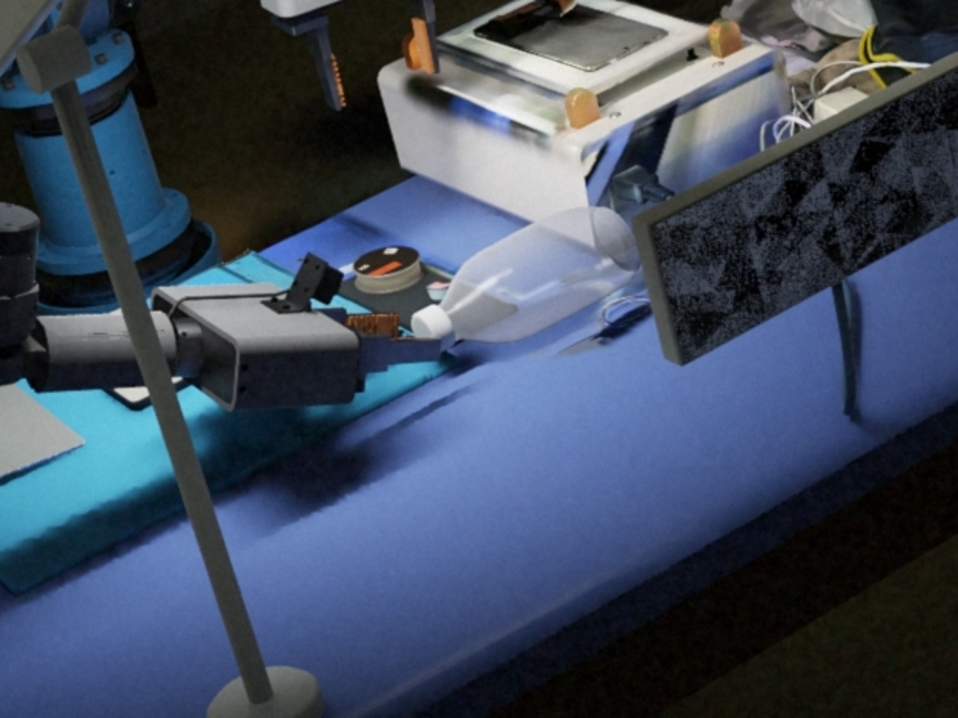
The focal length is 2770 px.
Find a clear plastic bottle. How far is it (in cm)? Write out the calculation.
Location: (539, 293)
Opposite edges: (515, 231), (560, 320)
Apparent size = √((560 - 515)² + (320 - 231)²) = 100 px
Real size ≈ 6.8 cm
Depth = focal length × real size / apparent size = 2770 × 6.8 / 100 = 188.4 cm
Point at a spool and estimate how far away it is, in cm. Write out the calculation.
Location: (390, 272)
Opposite edges: (356, 276), (418, 263)
Apparent size = √((418 - 356)² + (276 - 263)²) = 63 px
Real size ≈ 4.5 cm
Depth = focal length × real size / apparent size = 2770 × 4.5 / 63 = 197.9 cm
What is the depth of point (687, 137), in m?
1.936
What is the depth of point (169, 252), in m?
2.225
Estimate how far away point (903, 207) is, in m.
1.585
